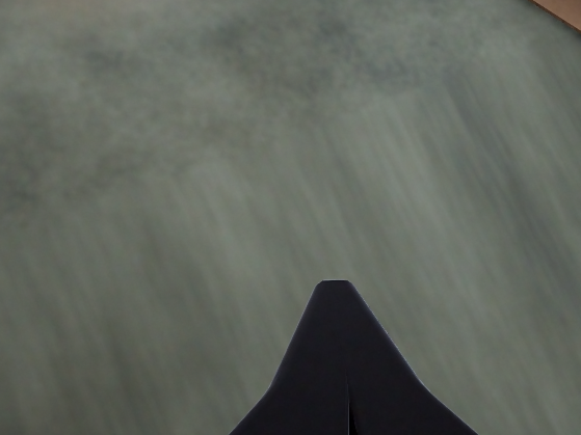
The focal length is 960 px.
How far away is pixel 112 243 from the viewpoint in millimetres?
530

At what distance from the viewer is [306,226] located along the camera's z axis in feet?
1.876

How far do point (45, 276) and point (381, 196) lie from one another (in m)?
0.209

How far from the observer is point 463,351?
1.908 feet

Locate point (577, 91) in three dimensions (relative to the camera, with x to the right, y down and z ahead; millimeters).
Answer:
(201, -88, 672)

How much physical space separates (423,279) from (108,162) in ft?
0.660

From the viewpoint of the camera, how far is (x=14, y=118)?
0.533 meters

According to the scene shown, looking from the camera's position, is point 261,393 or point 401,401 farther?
point 261,393

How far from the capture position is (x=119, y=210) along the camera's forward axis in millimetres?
537

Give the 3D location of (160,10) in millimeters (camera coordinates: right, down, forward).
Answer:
(-79, -125, 582)

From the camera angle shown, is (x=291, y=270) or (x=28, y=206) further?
(x=291, y=270)

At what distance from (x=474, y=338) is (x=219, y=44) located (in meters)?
0.238

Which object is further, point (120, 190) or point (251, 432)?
point (120, 190)

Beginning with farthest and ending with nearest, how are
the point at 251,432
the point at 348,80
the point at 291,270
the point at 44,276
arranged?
the point at 348,80
the point at 291,270
the point at 44,276
the point at 251,432

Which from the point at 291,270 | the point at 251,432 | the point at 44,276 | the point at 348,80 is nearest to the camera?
the point at 251,432

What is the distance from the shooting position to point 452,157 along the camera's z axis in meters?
0.621

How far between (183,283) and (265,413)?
0.455m

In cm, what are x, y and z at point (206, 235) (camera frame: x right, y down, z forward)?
(-4.8, 1.0, 54.9)

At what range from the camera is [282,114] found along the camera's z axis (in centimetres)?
58.9

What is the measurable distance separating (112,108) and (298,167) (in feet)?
0.379

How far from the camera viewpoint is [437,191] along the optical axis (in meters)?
0.609

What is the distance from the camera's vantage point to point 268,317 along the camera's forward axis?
54.7 cm

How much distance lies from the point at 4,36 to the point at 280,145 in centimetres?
17.1
